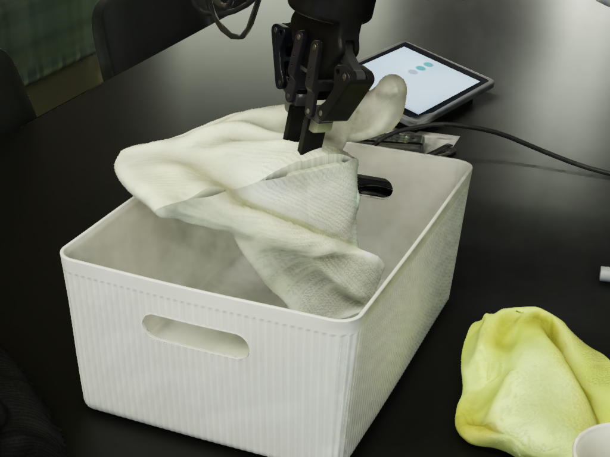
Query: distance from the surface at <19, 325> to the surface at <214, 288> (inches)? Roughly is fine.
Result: 9 inches
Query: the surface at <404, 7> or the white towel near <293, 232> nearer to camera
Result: the white towel near <293, 232>
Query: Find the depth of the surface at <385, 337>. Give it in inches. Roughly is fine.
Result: 37 inches
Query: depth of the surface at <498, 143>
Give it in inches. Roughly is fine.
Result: 65 inches
